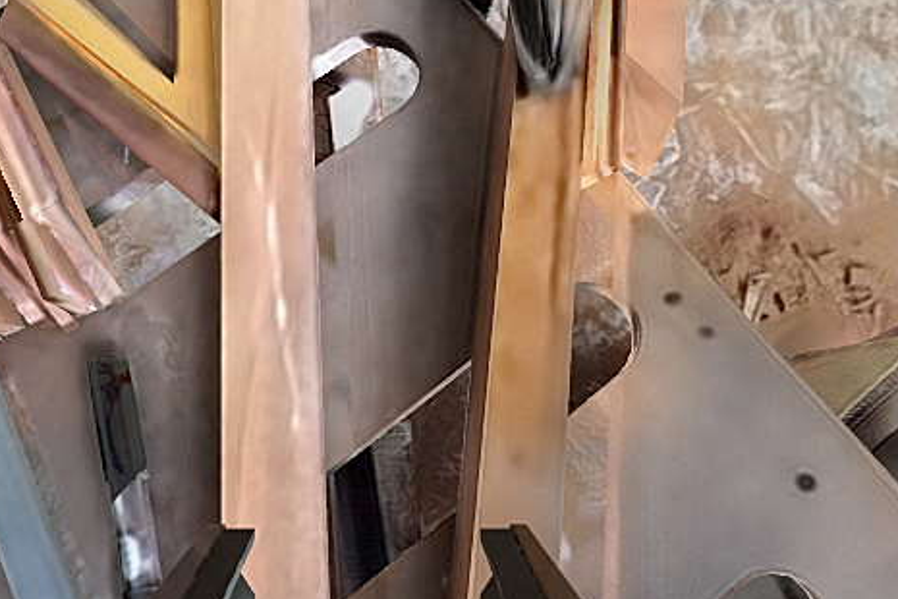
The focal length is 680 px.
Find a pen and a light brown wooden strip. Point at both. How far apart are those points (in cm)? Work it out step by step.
Pen: at (134, 491), depth ≈ 25.3 cm
Light brown wooden strip: at (261, 261), depth ≈ 25.3 cm
Difference in the image plane ≈ 9.8 cm
Depth difference = 25.3 − 25.3 = 0.0 cm
Total distance = √(difference in the image plane² + depth difference²) = √(9.8² + 0.0²) = 9.8 cm
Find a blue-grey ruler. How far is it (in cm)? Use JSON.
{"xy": [37, 584], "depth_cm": 25.2}
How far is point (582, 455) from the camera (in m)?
0.268
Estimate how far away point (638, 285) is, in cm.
28.5
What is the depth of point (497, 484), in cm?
21.9
